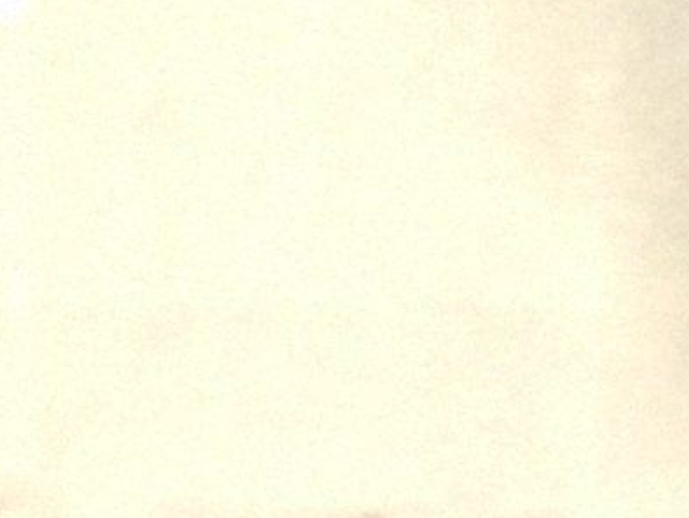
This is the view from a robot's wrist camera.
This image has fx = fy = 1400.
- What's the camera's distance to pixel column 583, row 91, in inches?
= 4.8
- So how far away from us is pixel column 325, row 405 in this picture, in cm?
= 12.6
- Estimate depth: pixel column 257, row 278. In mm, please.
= 123
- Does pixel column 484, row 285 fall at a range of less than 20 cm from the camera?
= yes
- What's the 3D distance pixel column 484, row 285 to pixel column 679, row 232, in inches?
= 0.7
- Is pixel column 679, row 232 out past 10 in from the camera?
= no
